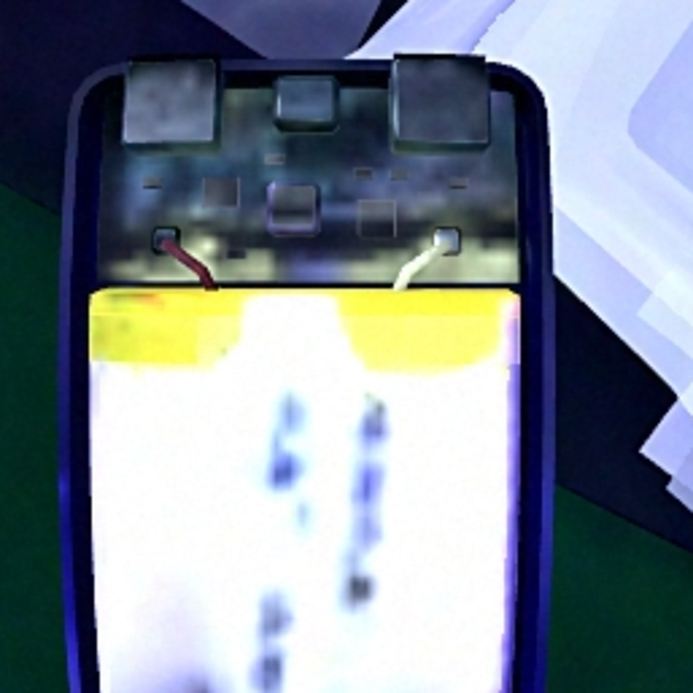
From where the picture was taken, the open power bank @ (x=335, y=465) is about 10.1 cm away.
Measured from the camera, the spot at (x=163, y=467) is 10.1 cm away.
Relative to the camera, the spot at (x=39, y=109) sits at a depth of 23.6 cm.
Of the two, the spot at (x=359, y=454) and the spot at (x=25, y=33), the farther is the spot at (x=25, y=33).
